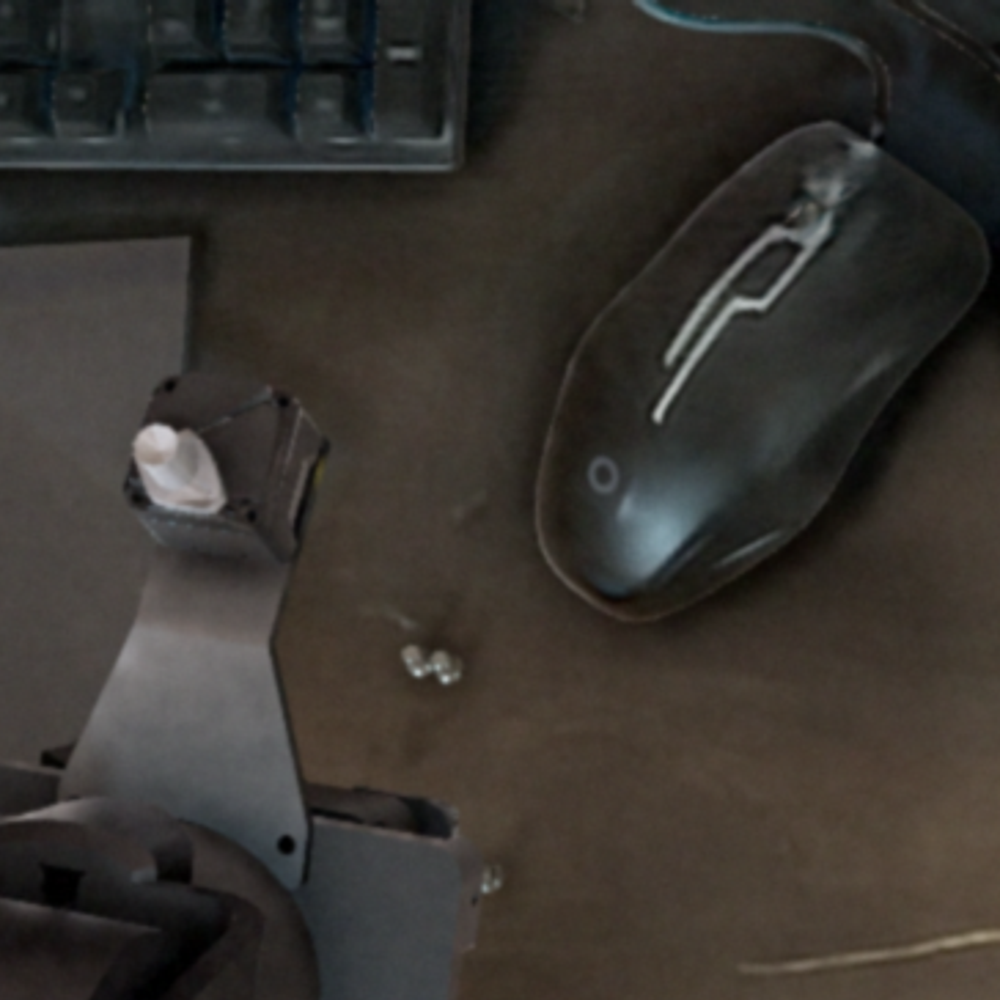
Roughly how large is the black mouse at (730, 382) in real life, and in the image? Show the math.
Actual size: about 12.2 cm
Edge pixels: (577, 591), (896, 159)
Size in pixels = sqrt((896 - 577)^2 + (591 - 159)^2) = 537 px
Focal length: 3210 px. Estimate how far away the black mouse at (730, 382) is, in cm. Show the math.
Distance = focal length * actual size / size in pixels = 3210 * 12.2 / 537 = 72.9 cm
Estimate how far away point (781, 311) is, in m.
0.704
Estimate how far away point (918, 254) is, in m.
0.717
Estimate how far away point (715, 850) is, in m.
0.712
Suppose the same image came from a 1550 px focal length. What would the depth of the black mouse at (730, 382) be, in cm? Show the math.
Distance = focal length * actual size / size in pixels = 1550 * 12.2 / 537 = 35.2 cm
